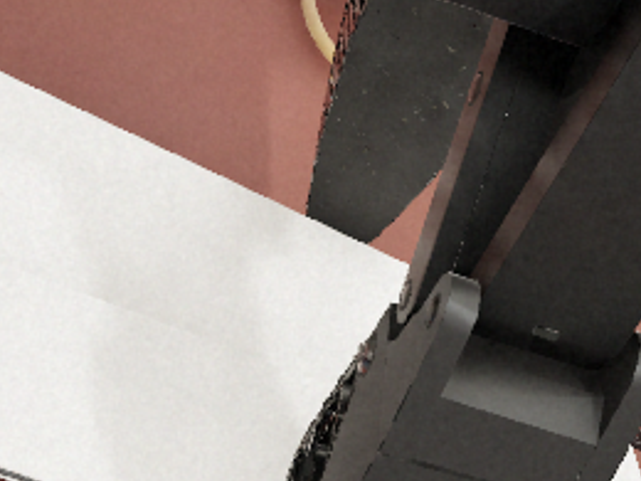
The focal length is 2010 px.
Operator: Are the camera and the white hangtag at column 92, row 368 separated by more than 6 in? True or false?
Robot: True.
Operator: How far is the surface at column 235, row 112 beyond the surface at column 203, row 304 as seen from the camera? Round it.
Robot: 3 in.
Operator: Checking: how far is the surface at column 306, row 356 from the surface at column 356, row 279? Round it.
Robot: 1 in.
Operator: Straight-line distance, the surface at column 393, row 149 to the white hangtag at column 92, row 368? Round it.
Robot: 3 in.
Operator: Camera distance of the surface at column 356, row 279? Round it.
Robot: 14 in.
